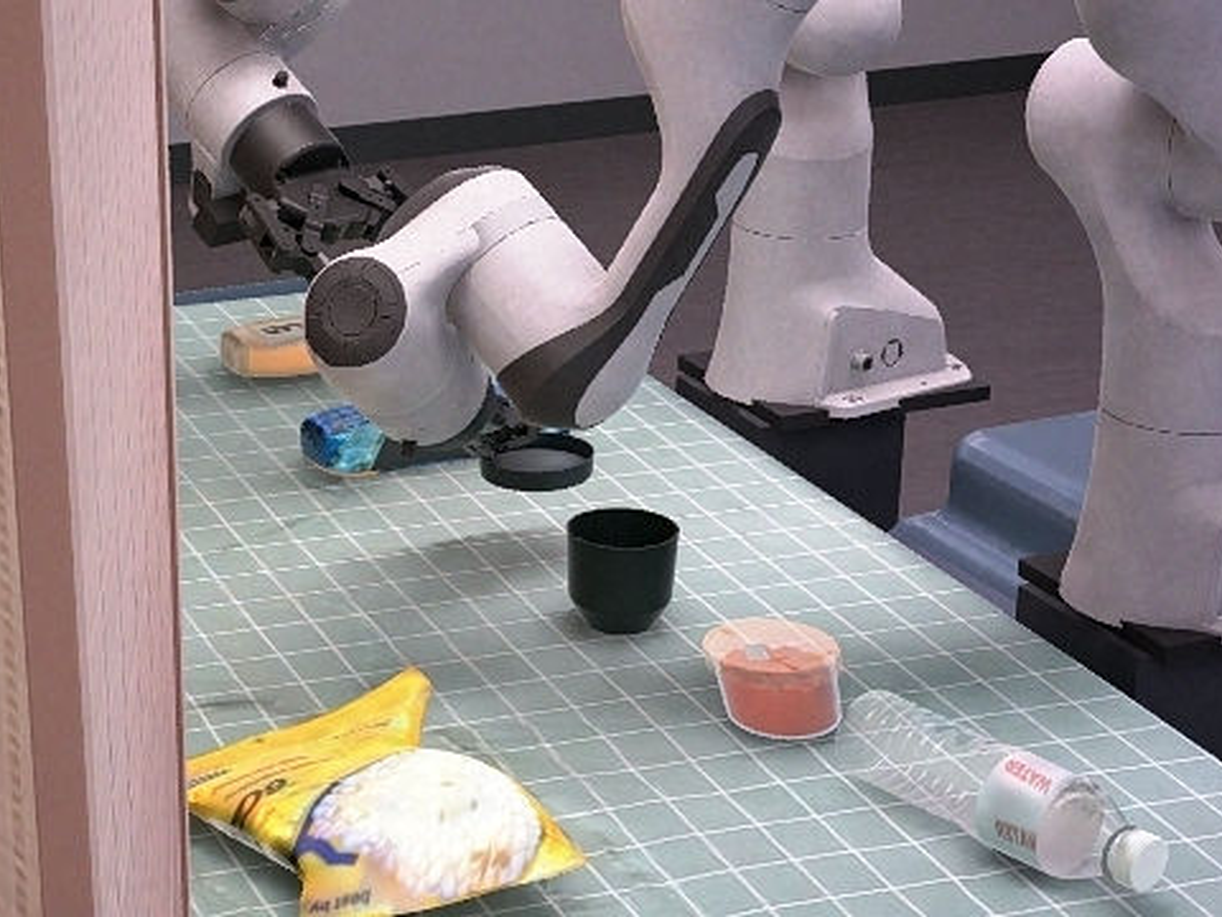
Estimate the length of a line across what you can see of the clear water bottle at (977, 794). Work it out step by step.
Actual size ~ 5.5 cm
Opposite edges: (962, 828), (1002, 743)
Apparent size = sqrt((1002 - 962)**2 + (828 - 743)**2) = 94 px
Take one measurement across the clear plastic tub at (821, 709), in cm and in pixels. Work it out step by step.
Actual size ~ 7.2 cm
Opposite edges: (725, 708), (840, 708)
Apparent size = 840 - 725 = 115 px
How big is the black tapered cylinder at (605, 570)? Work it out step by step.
Actual size ~ 7.2 cm
Opposite edges: (567, 570), (674, 570)
Apparent size = 674 - 567 = 107 px
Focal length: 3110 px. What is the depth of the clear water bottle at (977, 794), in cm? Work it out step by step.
Depth = focal length * actual size / apparent size = 3110 * 5.5 / 94 = 182.0 cm
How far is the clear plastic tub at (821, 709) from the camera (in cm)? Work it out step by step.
Depth = focal length * actual size / apparent size = 3110 * 7.2 / 115 = 194.7 cm
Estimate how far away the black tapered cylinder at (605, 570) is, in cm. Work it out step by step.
Depth = focal length * actual size / apparent size = 3110 * 7.2 / 107 = 209.3 cm
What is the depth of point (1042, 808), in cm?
176.8
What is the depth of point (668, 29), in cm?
183.5
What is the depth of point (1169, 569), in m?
2.107
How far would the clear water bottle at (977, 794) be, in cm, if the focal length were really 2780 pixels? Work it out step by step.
Depth = focal length * actual size / apparent size = 2780 * 5.5 / 94 = 162.7 cm
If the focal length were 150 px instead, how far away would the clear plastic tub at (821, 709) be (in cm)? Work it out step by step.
Depth = focal length * actual size / apparent size = 150 * 7.2 / 115 = 9.4 cm
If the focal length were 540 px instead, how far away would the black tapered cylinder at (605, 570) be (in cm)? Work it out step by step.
Depth = focal length * actual size / apparent size = 540 * 7.2 / 107 = 36.3 cm
